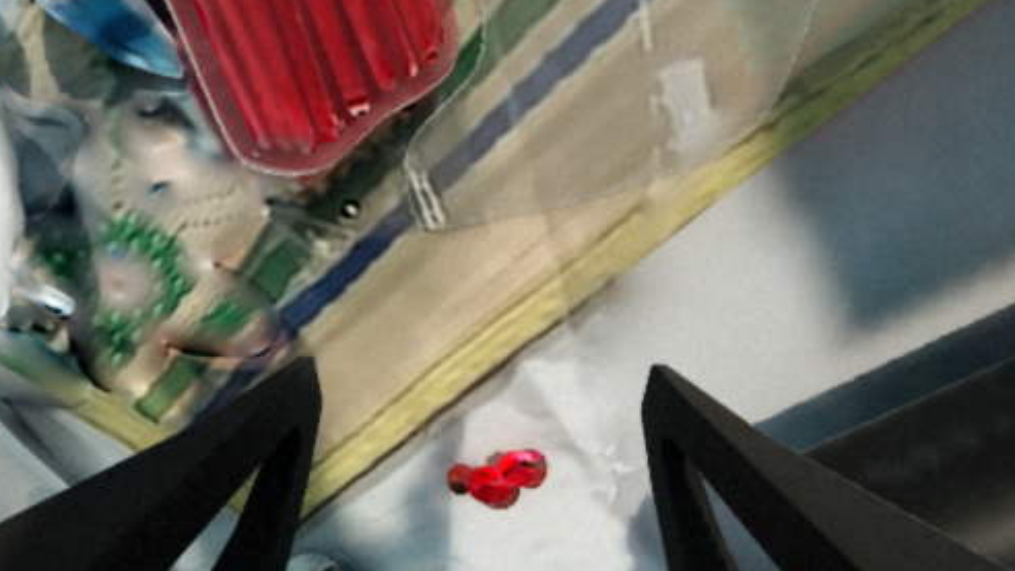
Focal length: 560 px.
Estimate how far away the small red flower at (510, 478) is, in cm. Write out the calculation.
True size ≈ 4.5 cm
Opposite edges: (456, 492), (546, 470)
Size in pixels = sqrt((546 - 456)^2 + (492 - 470)^2) = 93 px
Distance from the camera = focal length * true size / size in pixels = 560 * 4.5 / 93 = 27.1 cm
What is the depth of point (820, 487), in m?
0.070
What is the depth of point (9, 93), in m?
0.173
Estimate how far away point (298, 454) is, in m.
0.108
